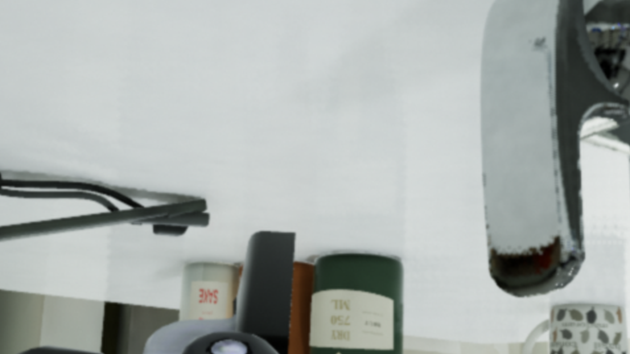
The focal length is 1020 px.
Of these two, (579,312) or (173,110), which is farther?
(579,312)

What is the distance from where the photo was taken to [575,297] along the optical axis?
1205 millimetres

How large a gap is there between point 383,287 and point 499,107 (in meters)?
0.72

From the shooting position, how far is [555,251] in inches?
8.03

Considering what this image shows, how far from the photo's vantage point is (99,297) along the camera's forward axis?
4.717ft

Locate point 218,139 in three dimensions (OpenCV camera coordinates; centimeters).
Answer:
(-5.5, -2.1, 57.4)

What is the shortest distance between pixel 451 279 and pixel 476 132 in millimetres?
572

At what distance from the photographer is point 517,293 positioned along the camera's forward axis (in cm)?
21.1

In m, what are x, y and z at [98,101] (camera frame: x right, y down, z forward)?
(-0.110, -0.039, 0.510)

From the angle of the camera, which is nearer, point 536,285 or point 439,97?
point 536,285

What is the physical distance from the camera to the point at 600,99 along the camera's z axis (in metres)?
0.22

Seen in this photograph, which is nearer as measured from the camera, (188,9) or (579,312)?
(188,9)

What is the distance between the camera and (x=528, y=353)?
4.299 feet

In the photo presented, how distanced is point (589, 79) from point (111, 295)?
124.0 centimetres

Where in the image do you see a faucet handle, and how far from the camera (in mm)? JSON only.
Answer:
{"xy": [592, 28], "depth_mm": 222}

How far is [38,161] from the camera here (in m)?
0.64

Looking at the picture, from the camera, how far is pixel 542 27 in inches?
8.65

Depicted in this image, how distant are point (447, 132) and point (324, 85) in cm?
9.9

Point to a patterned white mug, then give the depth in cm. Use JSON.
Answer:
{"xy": [580, 332], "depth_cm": 123.9}
